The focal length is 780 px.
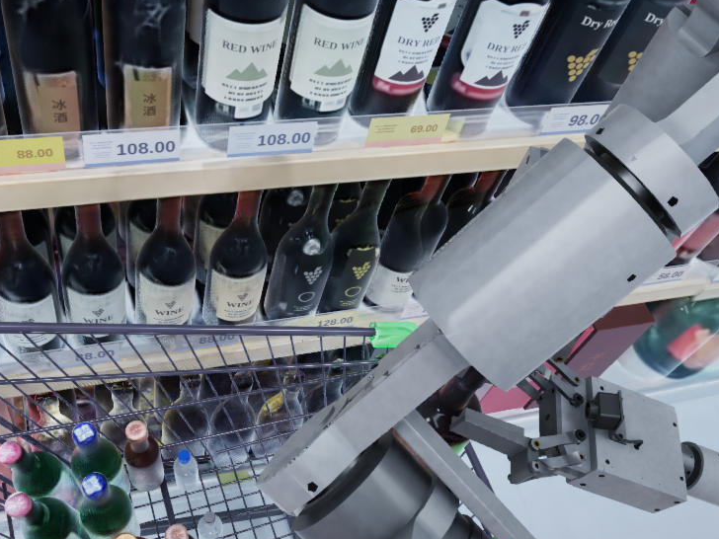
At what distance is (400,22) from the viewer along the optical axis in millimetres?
764

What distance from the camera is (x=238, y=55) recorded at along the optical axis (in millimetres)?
707

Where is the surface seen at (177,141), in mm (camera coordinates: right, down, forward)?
(-180, -126, 762)

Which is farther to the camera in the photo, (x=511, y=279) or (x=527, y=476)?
(x=527, y=476)

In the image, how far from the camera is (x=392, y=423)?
357mm

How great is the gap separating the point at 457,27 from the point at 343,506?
23.86 inches

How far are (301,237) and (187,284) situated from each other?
162mm

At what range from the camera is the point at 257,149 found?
31.66 inches

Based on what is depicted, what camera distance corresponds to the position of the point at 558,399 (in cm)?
66.9

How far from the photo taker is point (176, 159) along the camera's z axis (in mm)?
779

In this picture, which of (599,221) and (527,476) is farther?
(527,476)

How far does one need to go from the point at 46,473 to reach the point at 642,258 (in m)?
0.837

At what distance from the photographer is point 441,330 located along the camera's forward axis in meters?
0.338

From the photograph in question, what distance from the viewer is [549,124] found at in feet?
3.029

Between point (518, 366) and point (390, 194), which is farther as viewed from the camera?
point (390, 194)

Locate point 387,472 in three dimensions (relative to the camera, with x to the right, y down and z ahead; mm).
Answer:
(13, 96, 365)

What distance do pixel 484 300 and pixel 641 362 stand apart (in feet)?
5.268
